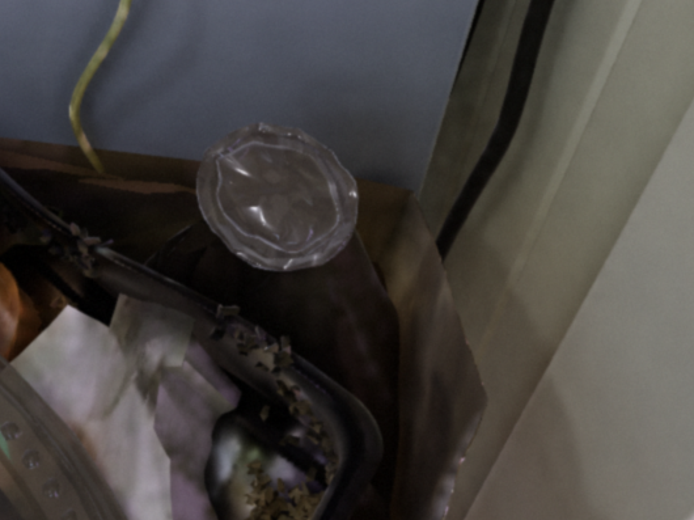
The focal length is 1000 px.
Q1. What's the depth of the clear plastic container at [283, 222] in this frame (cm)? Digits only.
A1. 29.8

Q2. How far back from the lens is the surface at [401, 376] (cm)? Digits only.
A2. 40.0

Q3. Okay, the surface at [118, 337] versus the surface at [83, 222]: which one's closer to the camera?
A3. surface at [118, 337]

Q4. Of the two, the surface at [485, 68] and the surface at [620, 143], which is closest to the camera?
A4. surface at [620, 143]

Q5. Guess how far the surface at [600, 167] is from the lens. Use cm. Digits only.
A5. 37.7

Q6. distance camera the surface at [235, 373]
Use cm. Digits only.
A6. 33.5

